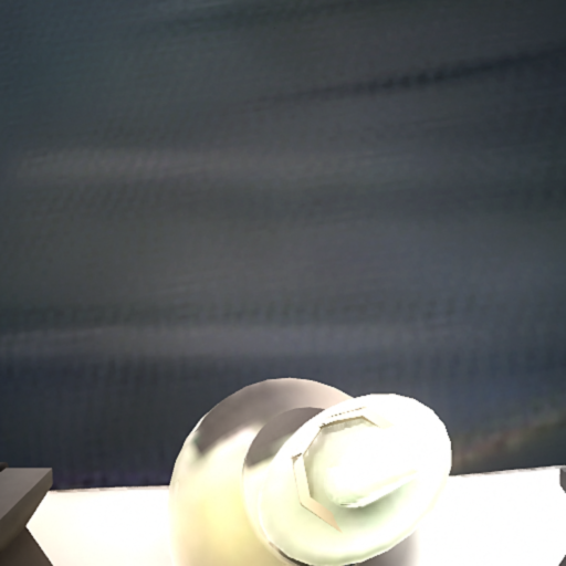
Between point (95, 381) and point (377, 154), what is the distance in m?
0.134

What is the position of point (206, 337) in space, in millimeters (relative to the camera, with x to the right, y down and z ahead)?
(-27, 19, 230)

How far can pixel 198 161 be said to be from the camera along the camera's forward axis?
25.4cm

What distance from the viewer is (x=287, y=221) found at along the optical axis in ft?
0.794

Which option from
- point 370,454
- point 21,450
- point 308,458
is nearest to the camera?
point 370,454

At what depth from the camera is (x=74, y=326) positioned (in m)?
0.233

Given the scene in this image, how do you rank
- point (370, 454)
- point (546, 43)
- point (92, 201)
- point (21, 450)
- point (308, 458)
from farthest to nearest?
point (546, 43)
point (92, 201)
point (21, 450)
point (308, 458)
point (370, 454)

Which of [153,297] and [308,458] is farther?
[153,297]

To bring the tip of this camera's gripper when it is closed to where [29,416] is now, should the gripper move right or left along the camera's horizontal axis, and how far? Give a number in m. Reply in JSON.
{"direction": "left", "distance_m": 0.091}

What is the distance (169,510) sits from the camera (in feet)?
0.453

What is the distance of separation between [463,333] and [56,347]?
0.143 metres

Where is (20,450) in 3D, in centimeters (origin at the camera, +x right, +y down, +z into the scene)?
(-9.0, 5.7, 22.5)

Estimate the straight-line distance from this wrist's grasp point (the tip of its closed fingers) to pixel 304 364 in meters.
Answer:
0.105

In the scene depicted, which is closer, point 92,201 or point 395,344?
point 395,344

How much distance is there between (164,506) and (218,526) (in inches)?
4.65

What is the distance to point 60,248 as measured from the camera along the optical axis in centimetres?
24.3

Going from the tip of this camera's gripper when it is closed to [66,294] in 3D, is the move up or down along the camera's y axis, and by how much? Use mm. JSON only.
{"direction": "up", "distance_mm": 34}

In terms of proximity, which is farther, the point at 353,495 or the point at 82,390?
the point at 82,390

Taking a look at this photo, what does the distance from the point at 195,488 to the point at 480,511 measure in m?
0.137

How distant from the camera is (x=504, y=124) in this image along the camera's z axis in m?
0.257

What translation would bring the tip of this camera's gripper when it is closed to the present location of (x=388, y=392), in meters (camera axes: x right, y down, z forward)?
(0.033, -0.001, 0.103)

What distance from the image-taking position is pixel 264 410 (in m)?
0.123

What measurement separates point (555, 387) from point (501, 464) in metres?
0.033

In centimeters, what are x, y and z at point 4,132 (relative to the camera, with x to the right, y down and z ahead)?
(-11.3, -6.1, 26.7)

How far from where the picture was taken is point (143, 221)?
0.807 feet

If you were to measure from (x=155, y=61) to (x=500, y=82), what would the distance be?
14.1 centimetres

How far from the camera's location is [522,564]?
21.8 cm
